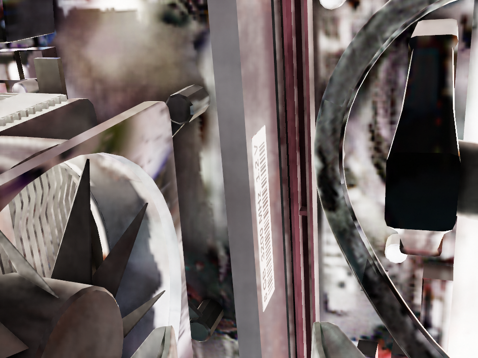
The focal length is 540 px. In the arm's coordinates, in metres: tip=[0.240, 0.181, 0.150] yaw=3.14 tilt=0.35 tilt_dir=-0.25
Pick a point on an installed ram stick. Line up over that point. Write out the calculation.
Installed ram stick: pixel (255, 197)
Where the gripper would land: (319, 193)
Offset right in the image ≈ -0.010 m
Offset up in the image ≈ 0.011 m
Image right, in the arm's axes = (cos(yaw), sin(yaw)) = (cos(3.14), sin(3.14)) = (-1.000, 0.002)
Image up, in the arm's axes = (-sin(yaw), cos(yaw)) = (-0.002, -1.000)
Move = offset right · image right + offset up · image up = -0.010 · (-1.000, 0.002) + 0.011 · (-0.002, -1.000) = (0.010, -0.011) m
New position = tip + move = (0.240, 0.181) + (0.010, -0.011) = (0.250, 0.170) m
Distance to move = √(0.010² + (-0.011)²) = 0.015 m
Lined up to begin with (within 0.02 m)? 0.015 < 0.02, so yes
